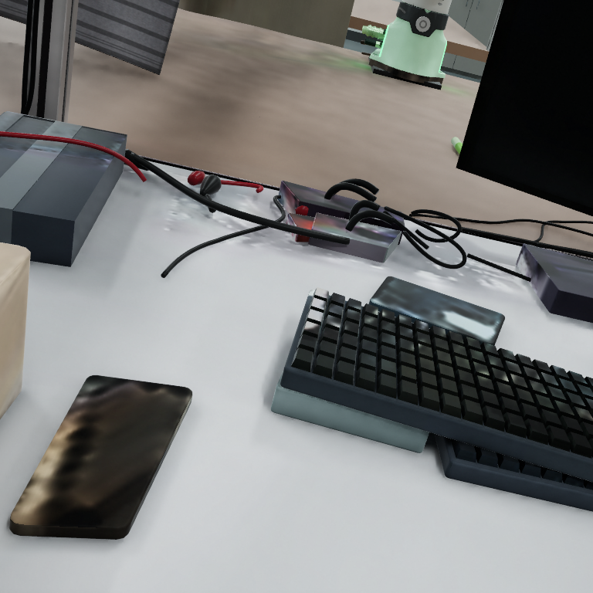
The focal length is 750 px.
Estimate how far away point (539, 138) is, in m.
0.618
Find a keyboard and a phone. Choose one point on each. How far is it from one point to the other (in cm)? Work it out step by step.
Keyboard: at (375, 360), depth ≈ 51.0 cm
Phone: at (72, 489), depth ≈ 38.6 cm
Difference in the image plane ≈ 17.1 cm
Depth difference = 51.0 - 38.6 = 12.4 cm
Distance = √(difference in the image plane² + depth difference²) = √(17.1² + 12.4²) = 21.1 cm
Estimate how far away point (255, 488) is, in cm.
43.4
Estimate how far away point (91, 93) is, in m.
1.050
